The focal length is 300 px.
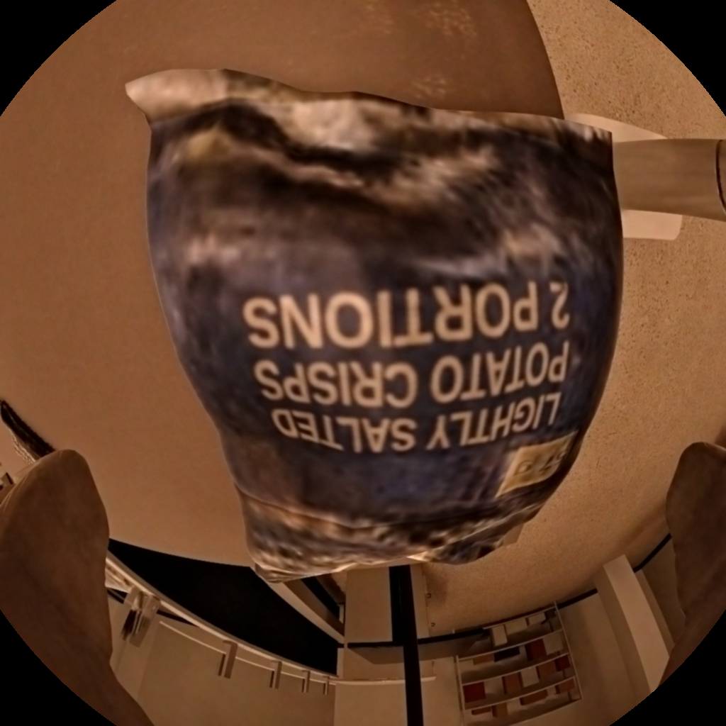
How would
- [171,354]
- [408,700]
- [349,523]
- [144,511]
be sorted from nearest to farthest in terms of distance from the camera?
[349,523]
[171,354]
[144,511]
[408,700]

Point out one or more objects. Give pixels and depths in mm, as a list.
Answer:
- blue chip bag (396,424): 53 mm

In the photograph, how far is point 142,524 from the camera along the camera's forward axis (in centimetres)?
17.2

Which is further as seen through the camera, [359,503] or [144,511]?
[144,511]

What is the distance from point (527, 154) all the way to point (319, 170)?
0.049 m

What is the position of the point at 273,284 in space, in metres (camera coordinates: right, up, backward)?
(-0.014, 0.013, -0.046)

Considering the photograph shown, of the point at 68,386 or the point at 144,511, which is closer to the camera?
the point at 68,386

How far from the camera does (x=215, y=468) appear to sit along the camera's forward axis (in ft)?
0.435

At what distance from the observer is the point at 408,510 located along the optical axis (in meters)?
0.066

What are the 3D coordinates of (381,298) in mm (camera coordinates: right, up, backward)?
(3, 10, -44)

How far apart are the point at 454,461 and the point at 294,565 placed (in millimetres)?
69

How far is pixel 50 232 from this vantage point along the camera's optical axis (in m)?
0.075

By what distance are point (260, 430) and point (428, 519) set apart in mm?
46

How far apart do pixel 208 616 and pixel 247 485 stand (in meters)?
1.239

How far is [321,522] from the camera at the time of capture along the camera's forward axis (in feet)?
0.231

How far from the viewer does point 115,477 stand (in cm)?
14.6

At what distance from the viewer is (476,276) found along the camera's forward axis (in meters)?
0.047

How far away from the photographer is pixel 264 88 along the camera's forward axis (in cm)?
4.1
